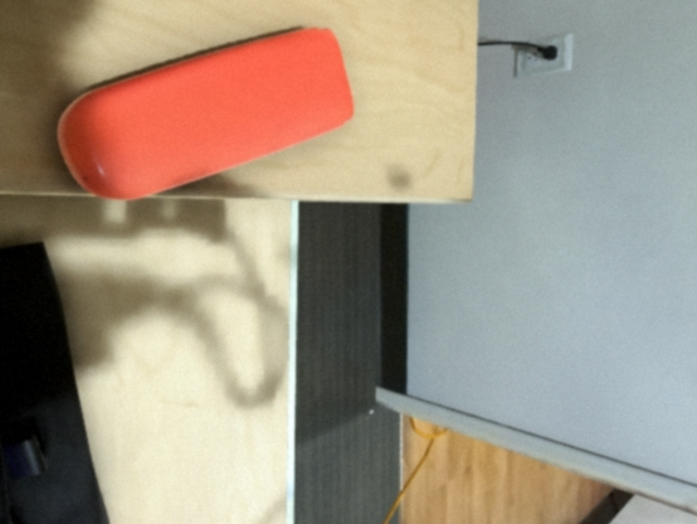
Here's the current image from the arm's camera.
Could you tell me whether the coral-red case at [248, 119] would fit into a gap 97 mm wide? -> yes
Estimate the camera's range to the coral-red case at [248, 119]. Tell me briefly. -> Maybe 195 mm.
